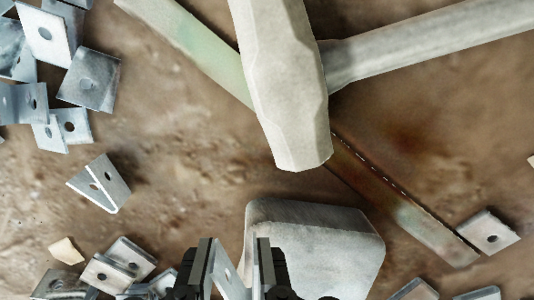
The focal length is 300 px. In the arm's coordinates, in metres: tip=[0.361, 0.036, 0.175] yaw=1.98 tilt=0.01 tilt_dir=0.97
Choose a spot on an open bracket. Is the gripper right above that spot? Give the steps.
Open bracket: pixel (41, 35)
Spot straight below the gripper: (238, 179)
Gap right in the image ≈ -0.128 m
Gap up in the image ≈ 0.112 m
Image right, in the arm's axes = (cos(yaw), sin(yaw)) = (cos(1.98), sin(1.98)) = (-0.398, 0.917)
Image up, in the arm's axes = (-sin(yaw), cos(yaw)) = (-0.917, -0.398)
Move = gap right * image right + gap up * image up = -0.128 * (-0.398, 0.917) + 0.112 * (-0.917, -0.398) = (-0.052, -0.162) m
Goal = tip + move = (0.361, 0.036) + (-0.052, -0.162) = (0.309, -0.126) m
Length of the move = sqrt((-0.052)^2 + (-0.162)^2) = 0.170 m
Lined up (within 0.02 m)? 0.170 >= 0.02, so no
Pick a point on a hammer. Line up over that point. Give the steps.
Hammer: pixel (280, 99)
Spot straight below the gripper: (238, 179)
Gap right in the image ≈ 0.027 m
Gap up in the image ≈ 0.075 m
Image right, in the arm's axes = (cos(yaw), sin(yaw)) = (cos(1.98), sin(1.98)) = (-0.398, 0.917)
Image up, in the arm's axes = (-sin(yaw), cos(yaw)) = (-0.917, -0.398)
Move = gap right * image right + gap up * image up = 0.027 * (-0.398, 0.917) + 0.075 * (-0.917, -0.398) = (-0.080, -0.005) m
Goal = tip + move = (0.361, 0.036) + (-0.080, -0.005) = (0.281, 0.031) m
Length of the move = sqrt((-0.080)^2 + (-0.005)^2) = 0.080 m
Lined up already (within 0.02 m)? 0.080 >= 0.02, so no
